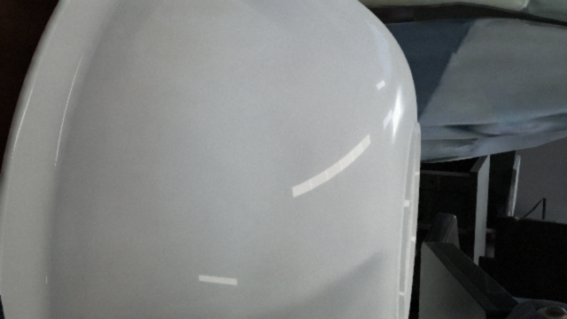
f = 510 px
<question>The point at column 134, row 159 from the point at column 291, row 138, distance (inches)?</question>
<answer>Approx. 1.3in</answer>
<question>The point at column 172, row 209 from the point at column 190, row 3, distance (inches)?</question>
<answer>Approx. 2.0in</answer>
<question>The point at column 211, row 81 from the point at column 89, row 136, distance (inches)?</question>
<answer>Approx. 1.1in</answer>
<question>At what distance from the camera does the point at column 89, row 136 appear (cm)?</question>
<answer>Approx. 10.3cm</answer>
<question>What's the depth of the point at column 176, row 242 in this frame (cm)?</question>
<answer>Approx. 10.2cm</answer>
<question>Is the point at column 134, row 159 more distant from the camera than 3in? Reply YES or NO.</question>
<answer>YES</answer>
